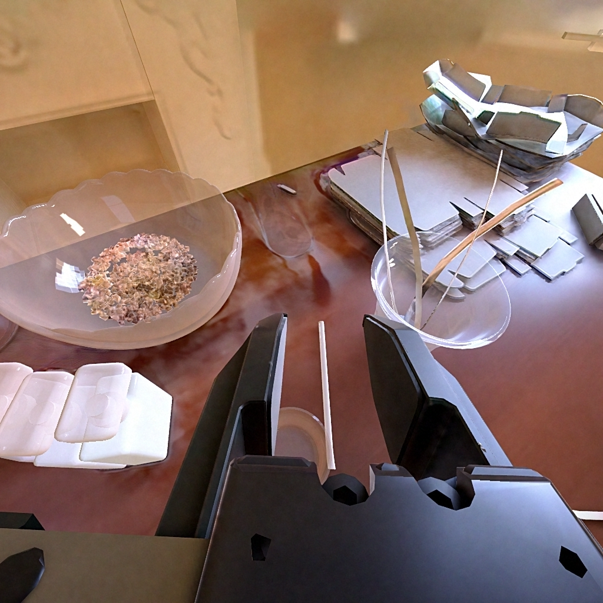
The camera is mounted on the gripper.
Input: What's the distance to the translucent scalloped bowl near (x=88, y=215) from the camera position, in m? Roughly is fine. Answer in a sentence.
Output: The camera is separated from the translucent scalloped bowl near (x=88, y=215) by 0.28 m.
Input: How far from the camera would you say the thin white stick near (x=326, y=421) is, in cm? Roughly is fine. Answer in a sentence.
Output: The camera sees the thin white stick near (x=326, y=421) at a depth of 22 cm.
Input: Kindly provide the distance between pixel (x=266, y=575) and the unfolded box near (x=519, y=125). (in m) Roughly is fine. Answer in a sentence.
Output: The direct distance between pixel (x=266, y=575) and the unfolded box near (x=519, y=125) works out to 0.52 m.
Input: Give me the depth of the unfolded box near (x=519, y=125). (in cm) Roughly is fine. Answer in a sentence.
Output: Looking through the camera, the unfolded box near (x=519, y=125) is about 36 cm away.
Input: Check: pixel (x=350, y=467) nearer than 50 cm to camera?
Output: yes
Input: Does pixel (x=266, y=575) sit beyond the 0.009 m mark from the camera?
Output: yes
